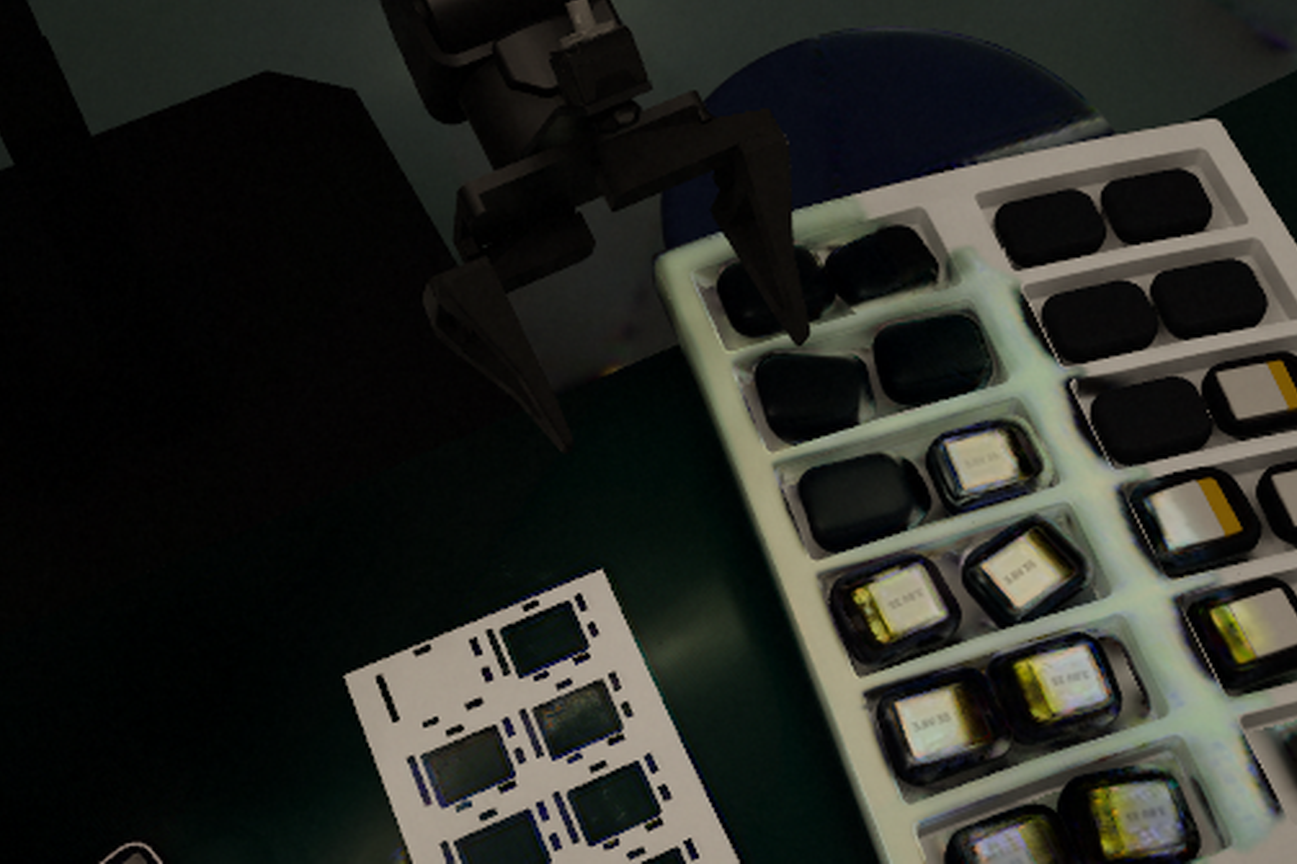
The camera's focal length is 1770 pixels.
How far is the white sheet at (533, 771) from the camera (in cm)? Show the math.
Actual size ≈ 11.5 cm
Opposite edges: (400, 827), (667, 716)
Apparent size = √((667 - 400)² + (827 - 716)²) = 289 px
Depth = focal length × actual size / apparent size = 1770 × 11.5 / 289 = 70.4 cm
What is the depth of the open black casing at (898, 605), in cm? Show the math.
Actual size ≈ 5.0 cm
Opposite edges: (838, 630), (948, 586)
Apparent size = √((948 - 838)² + (630 - 586)²) = 118 px
Depth = focal length × actual size / apparent size = 1770 × 5.0 / 118 = 75.0 cm
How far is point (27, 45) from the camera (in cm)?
106.1
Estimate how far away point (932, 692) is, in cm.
71.1
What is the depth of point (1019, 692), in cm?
71.3
